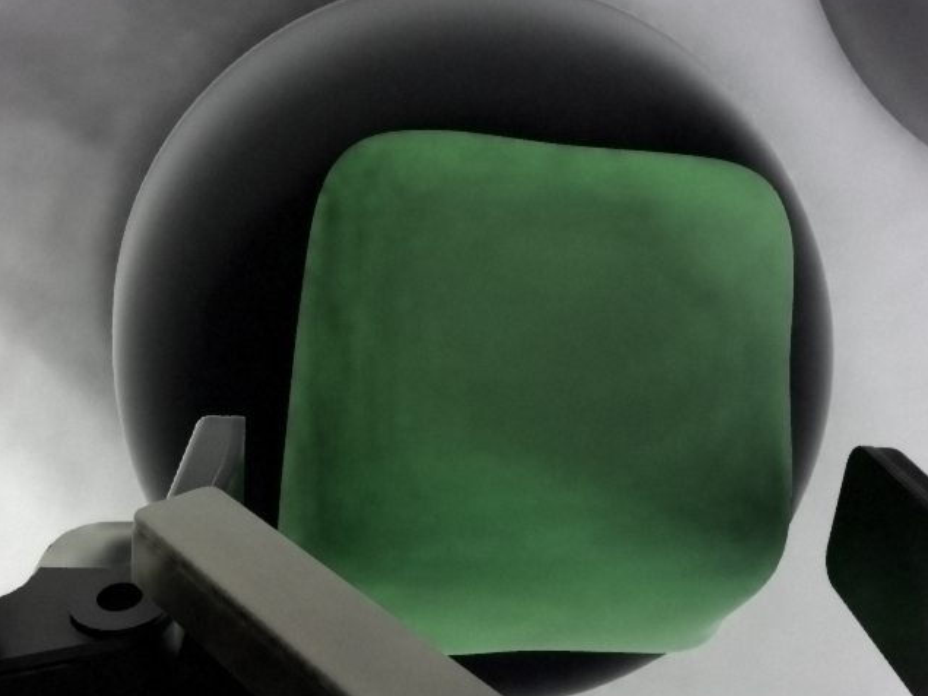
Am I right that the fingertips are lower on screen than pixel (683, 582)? No
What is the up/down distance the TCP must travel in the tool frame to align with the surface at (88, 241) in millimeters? Up: 7 mm
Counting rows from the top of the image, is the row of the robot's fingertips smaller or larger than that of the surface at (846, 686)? Smaller
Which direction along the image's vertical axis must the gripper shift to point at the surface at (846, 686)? Down
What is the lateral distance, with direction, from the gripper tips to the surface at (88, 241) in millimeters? Left: 92 mm
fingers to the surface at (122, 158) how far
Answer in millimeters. 134 mm
